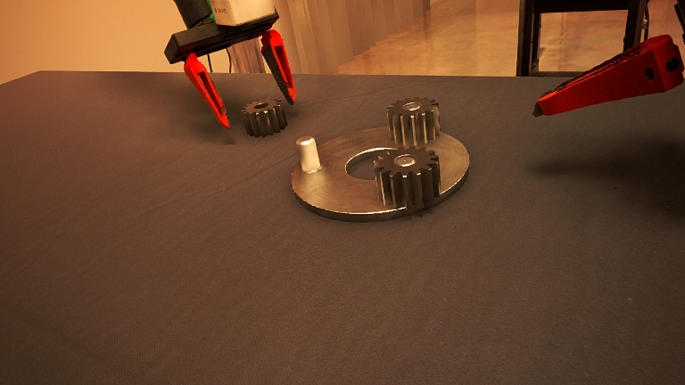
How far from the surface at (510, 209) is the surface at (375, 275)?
roughly 101 mm
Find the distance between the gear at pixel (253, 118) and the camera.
463 mm from the camera.
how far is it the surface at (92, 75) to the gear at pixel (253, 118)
Straight line: 562 mm.
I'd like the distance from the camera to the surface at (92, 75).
About 861 mm from the camera.
